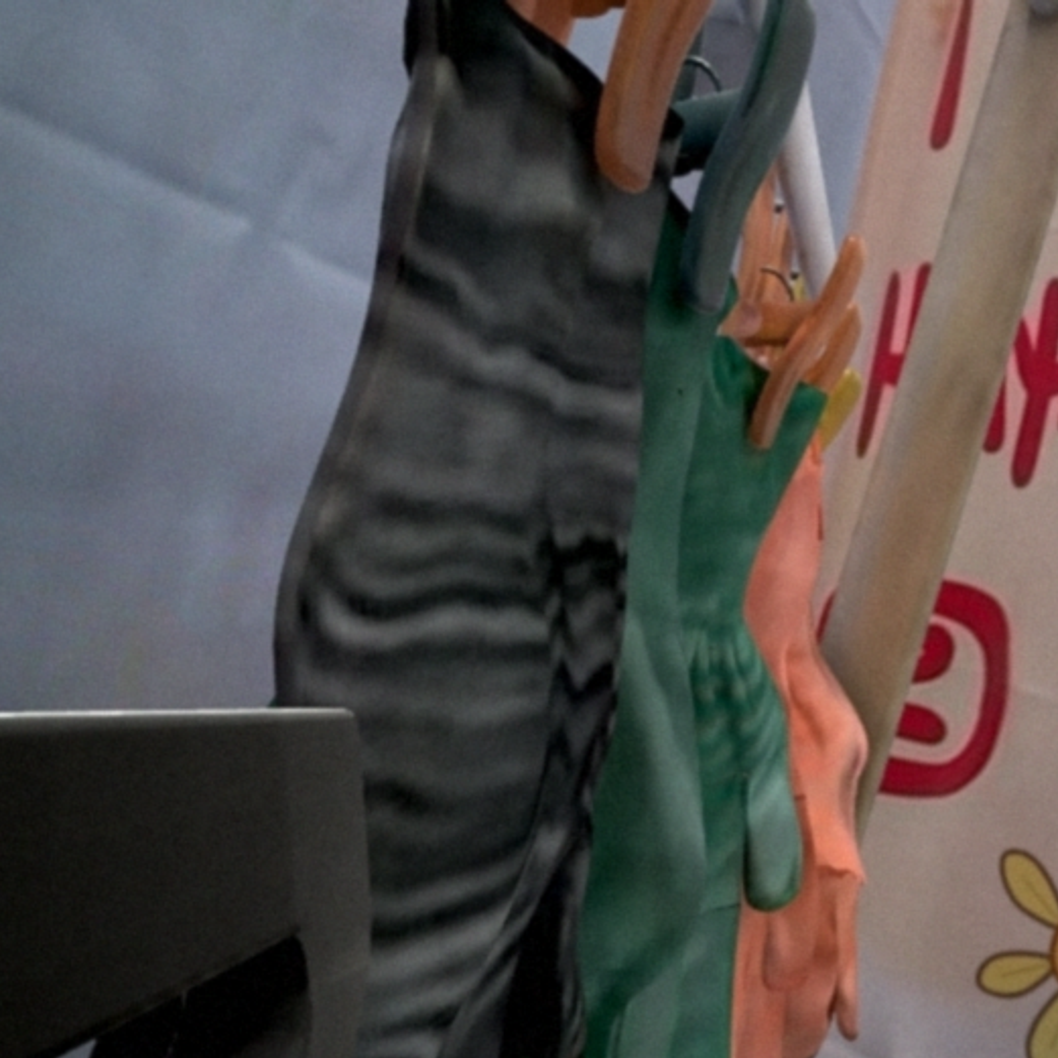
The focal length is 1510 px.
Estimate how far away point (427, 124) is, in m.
0.15
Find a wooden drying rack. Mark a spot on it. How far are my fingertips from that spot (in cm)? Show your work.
Where the fingertips would meet: pixel (772, 826), depth ~ 8.3 cm
Wooden drying rack: pixel (1052, 35), depth ~ 44.7 cm
Ahead = object depth - fingertip depth = 44.7 - 8.3 = 36.4 cm
Right of the fingertips ~ 11.3 cm
Down from the fingertips ~ -19.1 cm
Straight-line distance = sqrt(ahead**2 + right**2 + down**2) = sqrt(36.4**2 + 11.3**2 + (-19.1)**2) = 42.6 cm
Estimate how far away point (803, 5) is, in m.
0.22
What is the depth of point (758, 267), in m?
0.33
